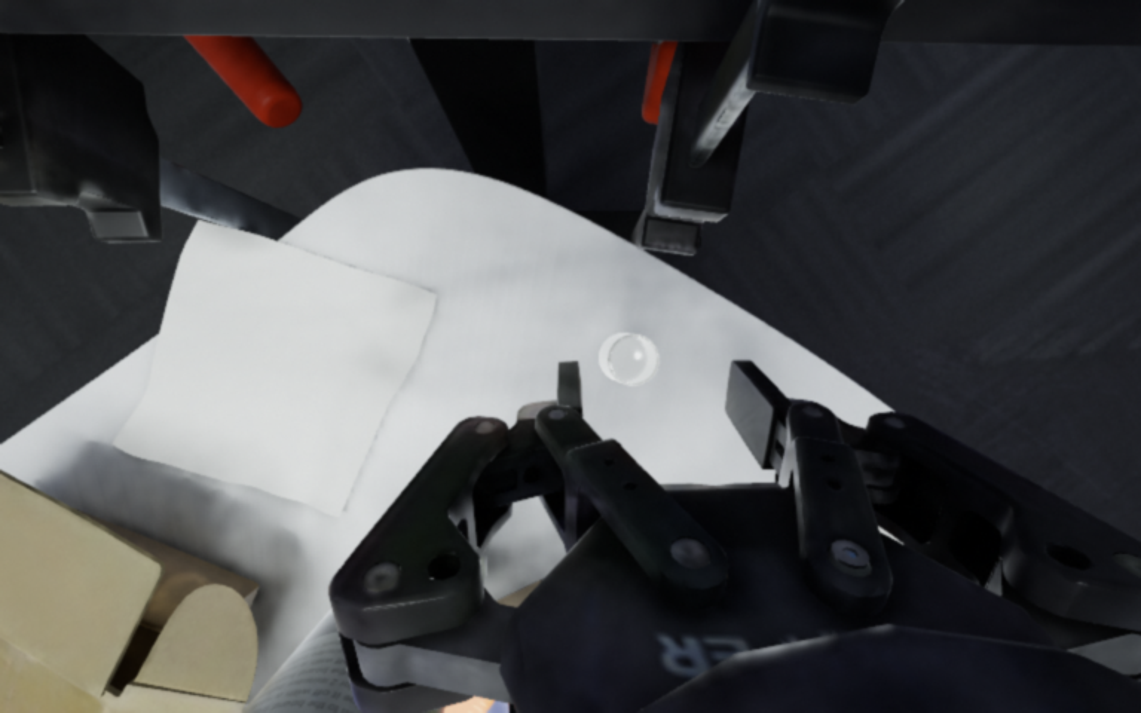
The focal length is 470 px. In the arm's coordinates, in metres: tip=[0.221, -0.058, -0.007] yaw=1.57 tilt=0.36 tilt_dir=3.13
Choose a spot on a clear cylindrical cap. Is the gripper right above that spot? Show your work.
Clear cylindrical cap: pixel (630, 369)
Where the gripper would land: (640, 375)
Gap right in the image ≈ -0.004 m
Gap up in the image ≈ 0.003 m
Image right, in the arm's axes = (cos(yaw), sin(yaw)) = (cos(1.57), sin(1.57)) = (0.001, 1.000)
Image up, in the arm's axes = (-sin(yaw), cos(yaw)) = (-1.000, 0.001)
Move = gap right * image right + gap up * image up = -0.004 * (0.001, 1.000) + 0.003 * (-1.000, 0.001) = (-0.003, -0.004) m
Target = tip + move = (0.221, -0.058) + (-0.003, -0.004) = (0.218, -0.062) m
Distance to move = sqrt((-0.003)^2 + (-0.004)^2) = 0.005 m
Lined up (within 0.02 m)? 0.005 < 0.02, so yes
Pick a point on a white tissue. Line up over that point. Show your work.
White tissue: pixel (259, 355)
Where the gripper would land: (640, 375)
Gap right in the image ≈ -0.179 m
Gap up in the image ≈ 0.010 m
Image right, in the arm's axes = (cos(yaw), sin(yaw)) = (cos(1.57), sin(1.57)) = (0.001, 1.000)
Image up, in the arm's axes = (-sin(yaw), cos(yaw)) = (-1.000, 0.001)
Move = gap right * image right + gap up * image up = -0.179 * (0.001, 1.000) + 0.010 * (-1.000, 0.001) = (-0.010, -0.179) m
Target = tip + move = (0.221, -0.058) + (-0.010, -0.179) = (0.211, -0.237) m
Distance to move = sqrt((-0.010)^2 + (-0.179)^2) = 0.179 m
Lined up to begin with (within 0.02 m)? 0.179 >= 0.02, so no
